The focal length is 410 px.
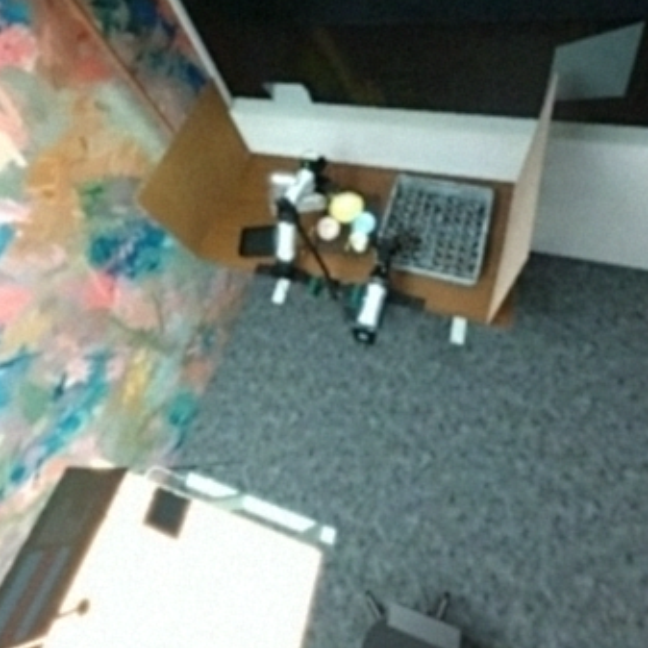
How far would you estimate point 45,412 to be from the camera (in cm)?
180.5

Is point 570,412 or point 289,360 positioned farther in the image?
point 289,360

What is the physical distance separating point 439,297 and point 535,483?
1151mm

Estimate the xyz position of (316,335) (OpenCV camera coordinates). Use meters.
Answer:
(-0.049, -0.002, 2.879)

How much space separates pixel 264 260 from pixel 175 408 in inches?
42.52

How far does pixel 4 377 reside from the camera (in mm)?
1577

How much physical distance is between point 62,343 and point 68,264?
32.8 centimetres

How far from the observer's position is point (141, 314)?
2103mm

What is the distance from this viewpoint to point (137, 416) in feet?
7.773

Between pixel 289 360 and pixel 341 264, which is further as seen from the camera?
pixel 289 360

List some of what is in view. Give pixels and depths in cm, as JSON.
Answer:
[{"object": "grey dishwasher rack", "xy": [479, 193], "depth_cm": 200.7}]

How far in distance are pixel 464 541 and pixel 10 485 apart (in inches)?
80.94

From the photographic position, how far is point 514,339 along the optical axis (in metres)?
2.604

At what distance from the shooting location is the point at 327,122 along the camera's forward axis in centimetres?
199.1

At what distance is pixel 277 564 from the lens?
1.861m

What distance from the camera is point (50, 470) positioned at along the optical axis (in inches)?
76.99

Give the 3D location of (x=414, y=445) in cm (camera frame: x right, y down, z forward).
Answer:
(51.4, 59.5, 259.6)

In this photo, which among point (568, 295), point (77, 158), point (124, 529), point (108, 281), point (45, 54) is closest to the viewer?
point (45, 54)
